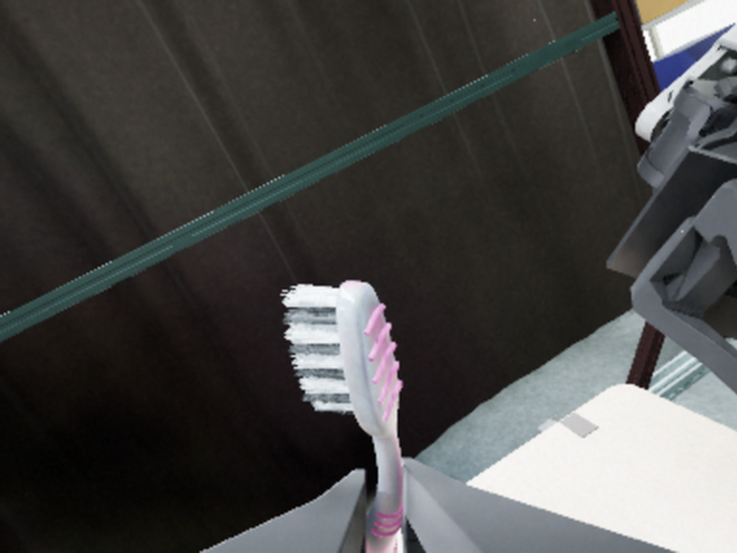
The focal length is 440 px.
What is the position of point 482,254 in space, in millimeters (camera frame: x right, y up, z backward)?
(395, 77, -1518)

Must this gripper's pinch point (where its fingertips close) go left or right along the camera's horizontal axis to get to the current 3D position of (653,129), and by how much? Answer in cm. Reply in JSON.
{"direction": "right", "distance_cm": 19.0}

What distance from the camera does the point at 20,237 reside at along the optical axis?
3.339 feet

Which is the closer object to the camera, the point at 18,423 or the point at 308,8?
the point at 18,423

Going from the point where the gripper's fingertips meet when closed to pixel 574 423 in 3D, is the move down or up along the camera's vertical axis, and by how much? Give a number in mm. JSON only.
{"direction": "down", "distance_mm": 99}

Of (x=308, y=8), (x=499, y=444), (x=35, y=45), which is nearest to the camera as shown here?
(x=35, y=45)

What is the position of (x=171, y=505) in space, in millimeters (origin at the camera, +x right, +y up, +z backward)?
(-530, -617, -1181)

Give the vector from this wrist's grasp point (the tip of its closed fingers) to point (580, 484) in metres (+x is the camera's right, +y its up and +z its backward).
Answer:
(0.183, -0.132, -0.280)

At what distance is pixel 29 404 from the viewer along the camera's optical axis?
1.05 m

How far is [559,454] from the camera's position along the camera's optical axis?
0.43 m

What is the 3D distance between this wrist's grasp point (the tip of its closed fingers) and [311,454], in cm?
126.3

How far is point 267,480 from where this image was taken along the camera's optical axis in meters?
1.25

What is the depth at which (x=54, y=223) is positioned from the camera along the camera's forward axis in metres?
1.07

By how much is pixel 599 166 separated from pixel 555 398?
0.84 meters

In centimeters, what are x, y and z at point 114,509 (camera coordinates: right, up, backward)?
(-66.2, -60.6, -114.1)

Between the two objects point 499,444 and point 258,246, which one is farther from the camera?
point 499,444

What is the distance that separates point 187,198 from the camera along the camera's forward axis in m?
1.15

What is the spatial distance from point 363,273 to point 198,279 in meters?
0.51

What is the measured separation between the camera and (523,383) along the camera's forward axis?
162.3 centimetres

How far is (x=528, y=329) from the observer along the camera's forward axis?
159.0 cm

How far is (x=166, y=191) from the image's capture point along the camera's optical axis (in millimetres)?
1115

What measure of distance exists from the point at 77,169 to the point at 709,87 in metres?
1.19

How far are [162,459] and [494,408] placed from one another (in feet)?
3.53

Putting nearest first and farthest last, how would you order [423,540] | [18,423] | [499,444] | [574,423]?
[423,540] < [574,423] < [18,423] < [499,444]

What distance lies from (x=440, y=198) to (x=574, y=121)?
1.811ft

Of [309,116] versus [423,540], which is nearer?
[423,540]

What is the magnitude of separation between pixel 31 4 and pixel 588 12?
1601mm
